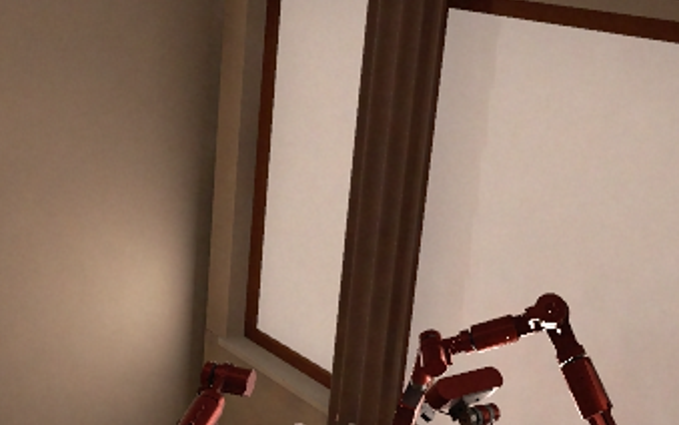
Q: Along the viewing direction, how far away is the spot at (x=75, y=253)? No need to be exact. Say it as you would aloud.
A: Two hundred ninety-nine centimetres
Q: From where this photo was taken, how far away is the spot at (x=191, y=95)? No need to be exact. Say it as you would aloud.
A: Three hundred nine centimetres
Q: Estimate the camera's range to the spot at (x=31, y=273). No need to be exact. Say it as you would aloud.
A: Two hundred ninety-two centimetres
